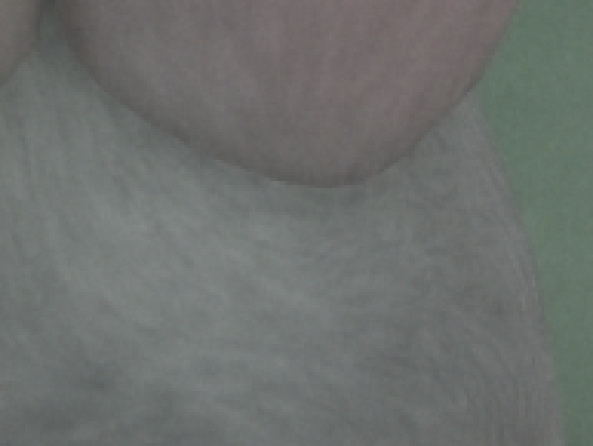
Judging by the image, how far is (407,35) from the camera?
11.0 cm

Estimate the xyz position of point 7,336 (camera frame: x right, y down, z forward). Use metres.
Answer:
(-0.016, 0.006, 0.111)

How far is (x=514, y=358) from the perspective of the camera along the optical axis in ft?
0.426

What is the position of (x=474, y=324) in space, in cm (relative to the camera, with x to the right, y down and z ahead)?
(1.1, 0.6, 12.7)

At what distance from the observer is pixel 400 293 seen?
0.399ft

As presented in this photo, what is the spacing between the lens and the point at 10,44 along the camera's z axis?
0.361 ft

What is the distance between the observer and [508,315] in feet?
0.427

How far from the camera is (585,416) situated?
0.331 meters

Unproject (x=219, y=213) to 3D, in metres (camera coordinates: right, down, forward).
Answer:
(-0.004, -0.001, 0.116)

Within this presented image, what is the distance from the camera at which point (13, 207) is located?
11.2cm

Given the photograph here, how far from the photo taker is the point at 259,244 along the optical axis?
117 mm

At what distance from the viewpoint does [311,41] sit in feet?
0.355
